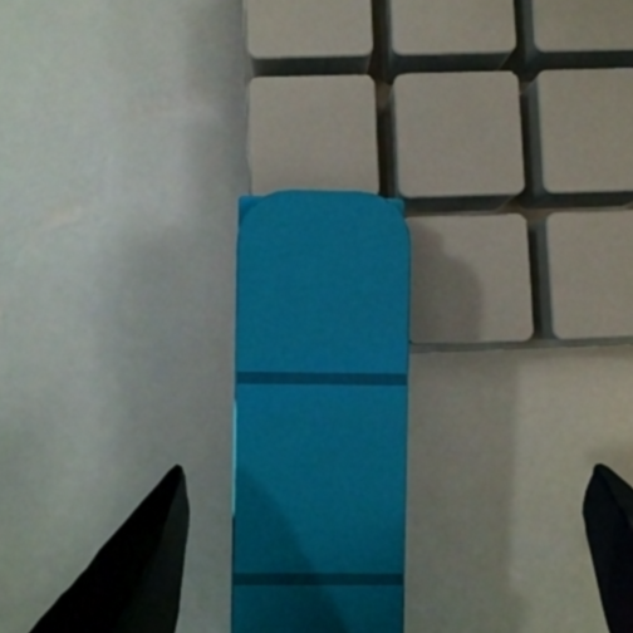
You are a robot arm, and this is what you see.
I'd like the distance from the camera to the blue block at (298, 462). Roughly is fine.

about 11cm

Find the depth of pixel (535, 103). Roughly is fine.

about 16cm

Pixel (166, 569) is less than 20cm from camera, true? Yes or no?

yes

What is the distance between the blue block at (298, 462) and pixel (166, 569), measured point to point? Roughly is fine.

about 3cm

Looking at this photo, what's the depth of pixel (346, 412)? Roughly is fine.

about 11cm

Looking at this photo, what's the depth of pixel (167, 603)? Roughly is fine.

about 9cm

